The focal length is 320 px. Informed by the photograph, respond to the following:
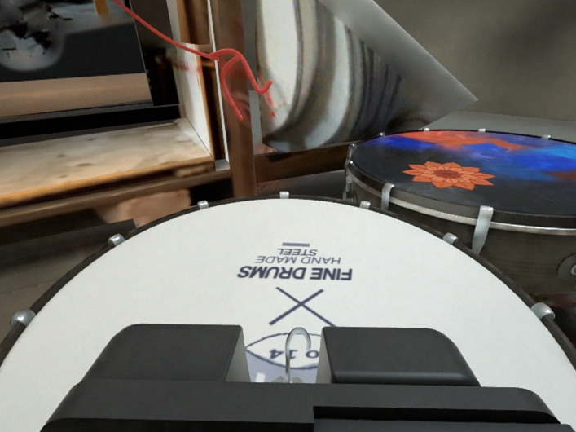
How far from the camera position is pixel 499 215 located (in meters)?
0.310

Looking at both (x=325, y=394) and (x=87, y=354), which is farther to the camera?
(x=87, y=354)

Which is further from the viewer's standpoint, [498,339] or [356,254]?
[356,254]

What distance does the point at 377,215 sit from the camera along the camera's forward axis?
0.366 m

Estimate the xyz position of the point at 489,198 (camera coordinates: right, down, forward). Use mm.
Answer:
(212, -18, 340)

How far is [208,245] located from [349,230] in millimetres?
145

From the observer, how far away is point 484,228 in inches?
12.38

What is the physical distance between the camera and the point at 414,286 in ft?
0.877

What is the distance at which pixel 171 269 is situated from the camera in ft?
0.917

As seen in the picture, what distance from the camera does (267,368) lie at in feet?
0.660

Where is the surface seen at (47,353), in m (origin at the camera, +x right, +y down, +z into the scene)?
(-0.154, 0.088, 0.207)

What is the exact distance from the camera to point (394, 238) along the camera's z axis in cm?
32.7

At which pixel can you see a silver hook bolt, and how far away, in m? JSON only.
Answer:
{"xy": [309, 345], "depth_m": 0.154}

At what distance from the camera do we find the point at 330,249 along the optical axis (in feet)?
1.012

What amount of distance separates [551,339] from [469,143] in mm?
399

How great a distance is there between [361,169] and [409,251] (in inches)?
6.38

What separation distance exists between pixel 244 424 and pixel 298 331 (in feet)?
0.425

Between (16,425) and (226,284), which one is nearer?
(16,425)
